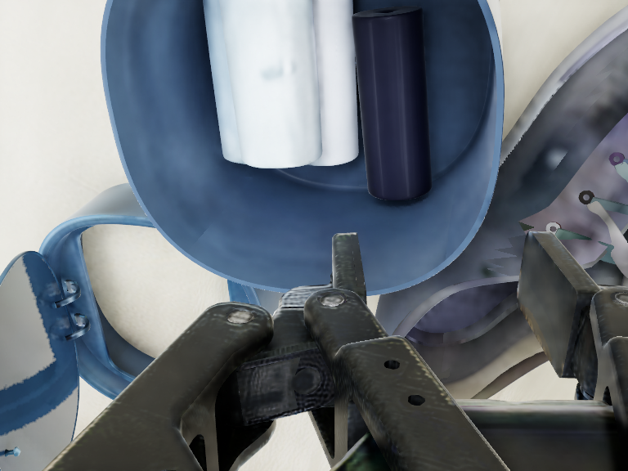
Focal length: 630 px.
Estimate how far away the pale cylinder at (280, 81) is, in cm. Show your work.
True size ≈ 3.5 cm
Opposite edges: (230, 86), (318, 78)
Apparent size = √((318 − 230)² + (86 − 78)²) = 88 px
Depth = focal length × true size ÷ apparent size = 630 × 3.5 ÷ 88 = 25.1 cm
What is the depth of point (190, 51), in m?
0.274
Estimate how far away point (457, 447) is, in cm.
7.9
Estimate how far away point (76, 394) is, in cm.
36.4
